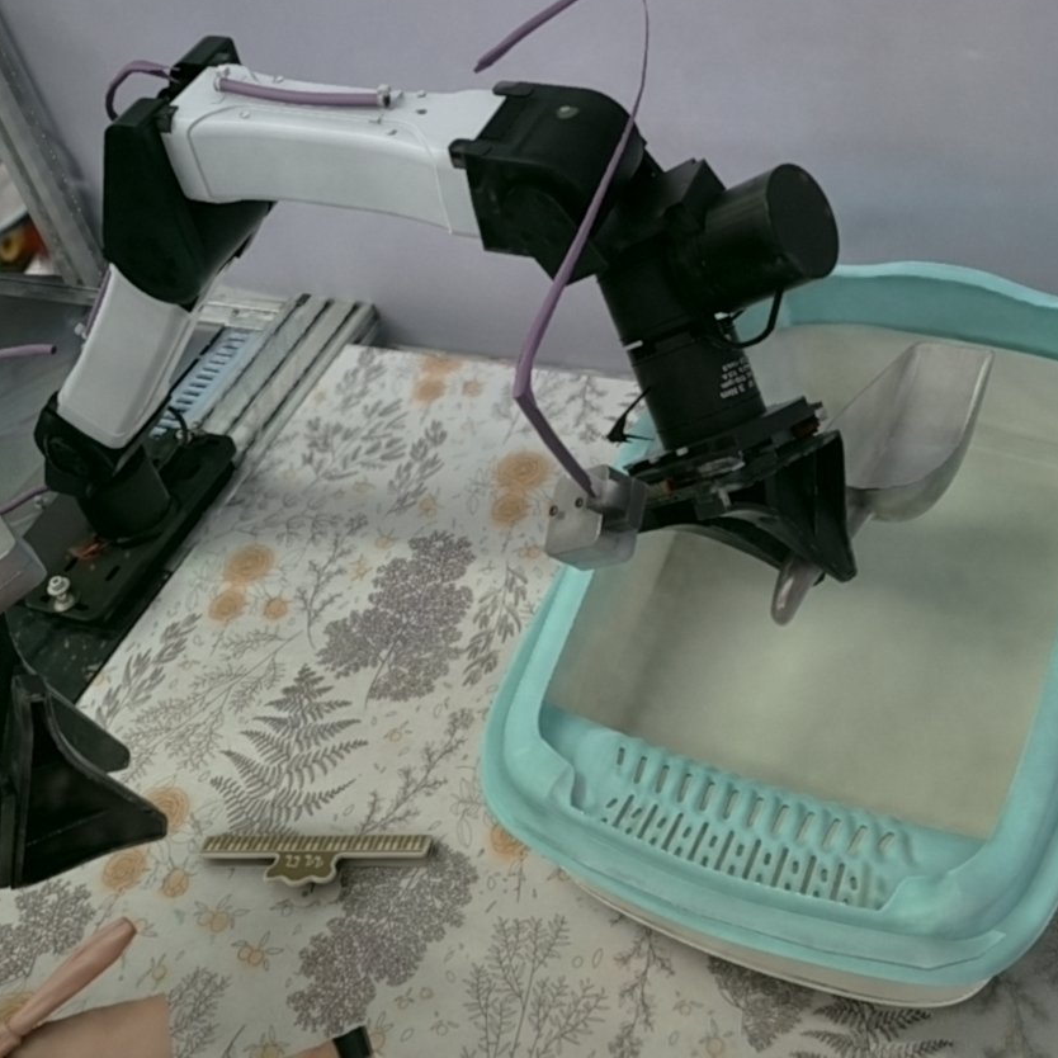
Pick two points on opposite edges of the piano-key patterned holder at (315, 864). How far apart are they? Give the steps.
Physical span ~ 4.4 cm
Edges: (315, 834), (315, 902)
Apparent span = 902 - 834 = 68 px
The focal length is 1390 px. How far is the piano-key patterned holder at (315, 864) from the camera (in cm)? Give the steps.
Distance from the camera = focal length * physical span / apparent span = 1390 * 4.4 / 68 = 89.9 cm
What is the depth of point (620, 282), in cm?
68.9
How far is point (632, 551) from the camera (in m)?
0.650
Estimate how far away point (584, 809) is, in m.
0.740
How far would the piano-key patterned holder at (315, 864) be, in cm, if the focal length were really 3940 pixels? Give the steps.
Distance from the camera = focal length * physical span / apparent span = 3940 * 4.4 / 68 = 254.9 cm
